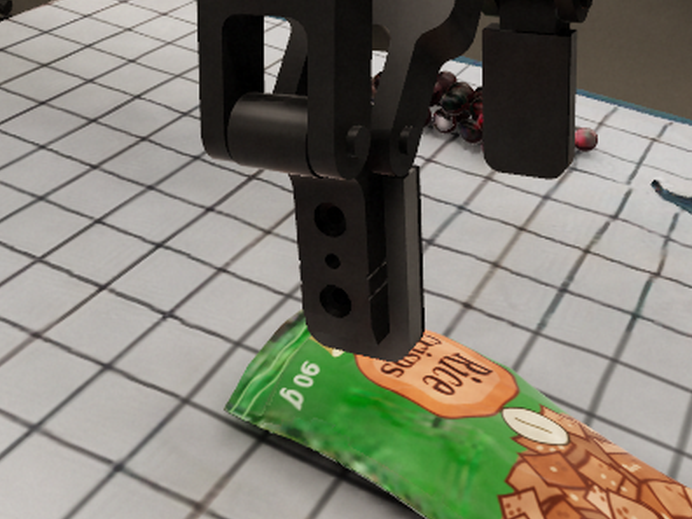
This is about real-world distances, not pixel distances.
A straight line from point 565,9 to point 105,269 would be 34.6 centimeters long.
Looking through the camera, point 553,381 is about 52.6 centimeters away.
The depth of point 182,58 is 79.5 centimeters.
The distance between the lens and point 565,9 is 25.8 centimeters.
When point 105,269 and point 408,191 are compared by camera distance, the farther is point 105,269.
